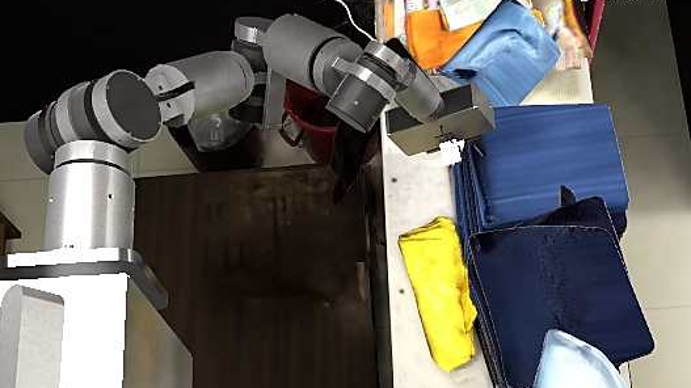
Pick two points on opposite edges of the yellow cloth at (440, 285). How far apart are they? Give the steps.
Physical size ≈ 26.5 cm
Edge pixels: (423, 225), (464, 364)
Size in the image = √((464 - 423)² + (364 - 225)²) = 145 px
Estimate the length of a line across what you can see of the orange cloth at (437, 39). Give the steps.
Physical size ≈ 11.8 cm
Edge pixels: (406, 39), (467, 39)
Size in the image = 467 - 406 = 61 px
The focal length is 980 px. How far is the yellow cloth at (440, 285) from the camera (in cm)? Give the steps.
Distance = focal length · physical size / size in the image = 980 · 26.5 / 145 = 179.1 cm
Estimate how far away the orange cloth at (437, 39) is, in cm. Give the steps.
Distance = focal length · physical size / size in the image = 980 · 11.8 / 61 = 189.6 cm
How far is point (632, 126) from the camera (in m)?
3.22
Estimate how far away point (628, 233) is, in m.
3.09
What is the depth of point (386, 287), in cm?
305.4
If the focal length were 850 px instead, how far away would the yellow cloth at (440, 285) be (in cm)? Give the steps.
Distance = focal length · physical size / size in the image = 850 · 26.5 / 145 = 155.3 cm
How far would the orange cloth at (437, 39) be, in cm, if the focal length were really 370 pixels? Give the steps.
Distance = focal length · physical size / size in the image = 370 · 11.8 / 61 = 71.6 cm
